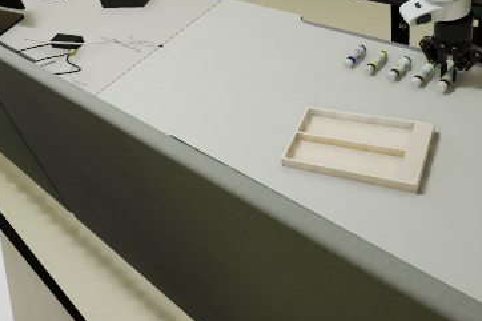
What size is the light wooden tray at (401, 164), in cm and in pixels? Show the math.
True span ≈ 27.8 cm
Edges: (294, 132), (425, 159)
Span in pixels = sqrt((425 - 294)^2 + (159 - 132)^2) = 134 px
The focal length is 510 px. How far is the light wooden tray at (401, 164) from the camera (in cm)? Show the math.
Distance from the camera = focal length * true span / span in pixels = 510 * 27.8 / 134 = 105.8 cm
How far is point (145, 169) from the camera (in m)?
0.83
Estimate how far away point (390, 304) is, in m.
0.51
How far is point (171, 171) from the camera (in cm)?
74.2
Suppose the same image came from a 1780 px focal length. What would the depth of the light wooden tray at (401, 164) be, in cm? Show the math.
Distance from the camera = focal length * true span / span in pixels = 1780 * 27.8 / 134 = 369.3 cm
